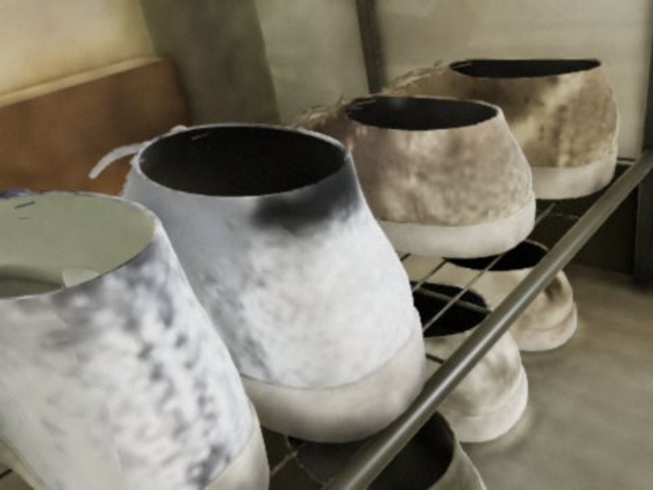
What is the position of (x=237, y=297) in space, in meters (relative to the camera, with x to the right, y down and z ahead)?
(-0.035, 0.021, 0.230)

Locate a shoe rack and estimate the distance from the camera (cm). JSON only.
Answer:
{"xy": [493, 330], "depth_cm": 28.9}

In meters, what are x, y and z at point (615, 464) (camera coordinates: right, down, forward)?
(0.178, 0.135, 0.344)

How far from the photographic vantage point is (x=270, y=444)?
33.1cm

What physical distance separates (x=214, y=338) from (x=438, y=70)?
1.056 ft

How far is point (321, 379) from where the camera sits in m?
0.228

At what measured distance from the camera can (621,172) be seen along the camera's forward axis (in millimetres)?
477

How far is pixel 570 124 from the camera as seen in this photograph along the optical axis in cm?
37.6

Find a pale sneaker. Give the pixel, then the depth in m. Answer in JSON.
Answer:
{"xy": [140, 353], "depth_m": 0.186}

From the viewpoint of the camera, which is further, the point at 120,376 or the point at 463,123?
the point at 463,123

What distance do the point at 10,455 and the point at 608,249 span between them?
0.485 m

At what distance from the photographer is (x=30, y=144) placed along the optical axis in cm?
54.0

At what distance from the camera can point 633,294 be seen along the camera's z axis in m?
0.488

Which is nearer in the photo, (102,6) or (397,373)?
(397,373)

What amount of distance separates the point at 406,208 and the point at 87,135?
374 mm

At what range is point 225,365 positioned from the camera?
0.211m

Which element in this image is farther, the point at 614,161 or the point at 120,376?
the point at 614,161

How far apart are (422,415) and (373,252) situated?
0.260 feet

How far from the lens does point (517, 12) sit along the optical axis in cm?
48.0
